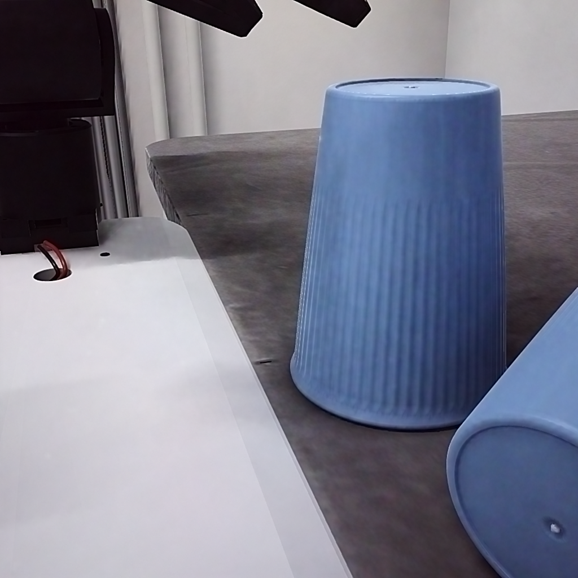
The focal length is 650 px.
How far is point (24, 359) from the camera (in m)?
0.26
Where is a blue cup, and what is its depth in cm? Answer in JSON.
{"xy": [397, 292], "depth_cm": 20.6}
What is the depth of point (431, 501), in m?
0.19
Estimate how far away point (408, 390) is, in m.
0.21
